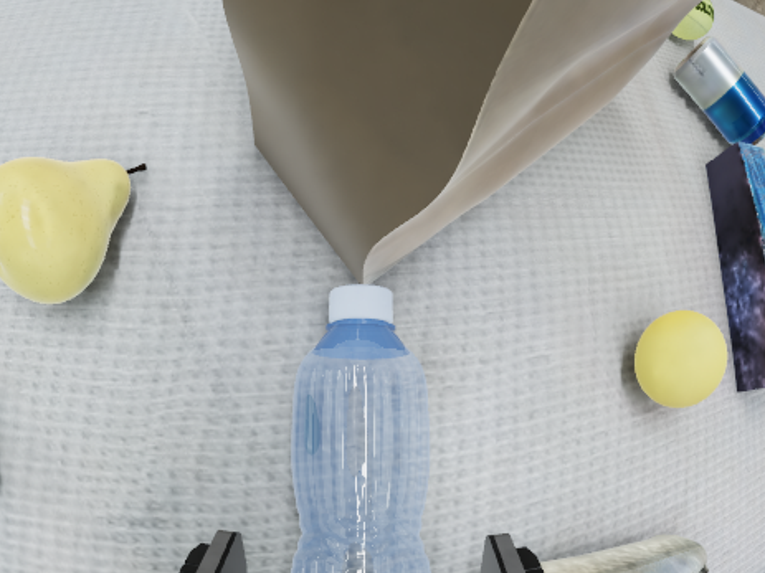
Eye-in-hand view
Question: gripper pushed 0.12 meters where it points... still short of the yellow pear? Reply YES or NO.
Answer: NO

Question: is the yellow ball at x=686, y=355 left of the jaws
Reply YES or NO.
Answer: NO

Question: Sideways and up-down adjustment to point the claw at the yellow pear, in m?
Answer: 0.138 meters left, 0.108 meters up

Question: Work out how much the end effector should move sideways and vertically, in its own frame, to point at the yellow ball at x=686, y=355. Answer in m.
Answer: 0.182 meters right, 0.025 meters up

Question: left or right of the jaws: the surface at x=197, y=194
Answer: Left

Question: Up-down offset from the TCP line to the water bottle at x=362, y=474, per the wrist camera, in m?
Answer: 0.006 meters up

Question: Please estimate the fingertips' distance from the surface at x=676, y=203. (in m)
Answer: Approx. 0.355 meters

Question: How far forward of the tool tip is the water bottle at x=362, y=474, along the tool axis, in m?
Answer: Approx. 0.042 meters

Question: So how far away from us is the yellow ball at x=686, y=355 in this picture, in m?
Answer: Approx. 0.225 meters

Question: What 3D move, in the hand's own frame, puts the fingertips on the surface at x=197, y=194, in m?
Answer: 0.099 meters left, 0.116 meters up, 0.139 meters forward

